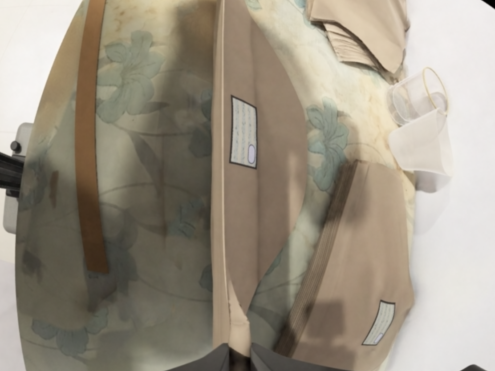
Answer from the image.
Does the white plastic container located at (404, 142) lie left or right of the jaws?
Right, that's it.
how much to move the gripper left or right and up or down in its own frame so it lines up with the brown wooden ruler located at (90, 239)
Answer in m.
The in-plane displacement from the gripper axis to the brown wooden ruler located at (90, 239) amounts to 0.153m to the left and 0.028m up.
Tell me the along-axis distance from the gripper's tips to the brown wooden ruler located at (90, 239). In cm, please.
14.8cm more.
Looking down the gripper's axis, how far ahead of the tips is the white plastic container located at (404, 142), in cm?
About 24.1cm, forward only.
